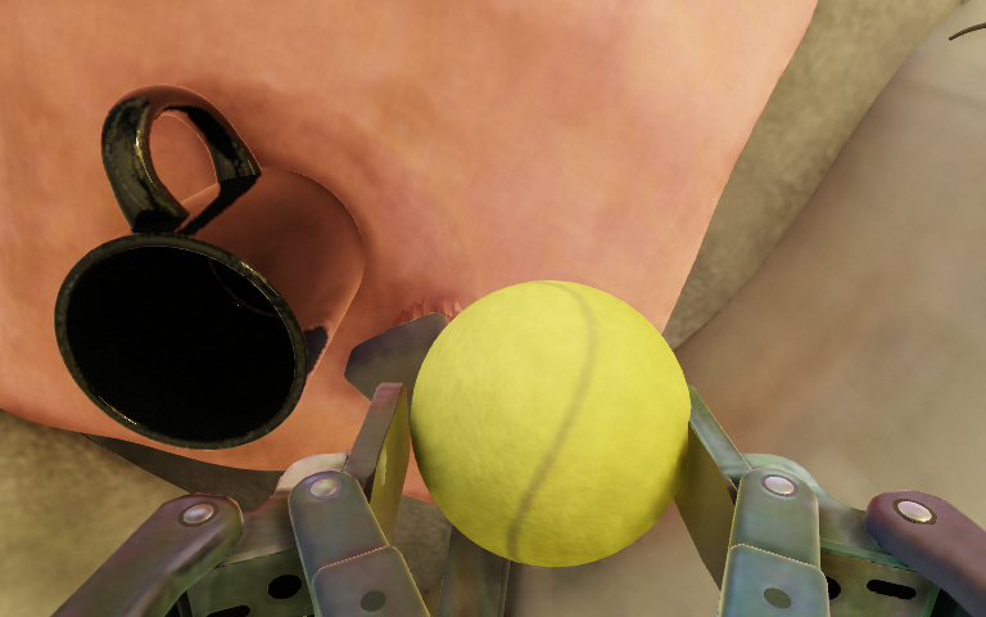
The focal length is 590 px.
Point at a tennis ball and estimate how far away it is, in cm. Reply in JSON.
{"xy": [514, 460], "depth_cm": 10.8}
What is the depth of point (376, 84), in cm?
25.0
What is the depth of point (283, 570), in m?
0.09
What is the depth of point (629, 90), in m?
0.24
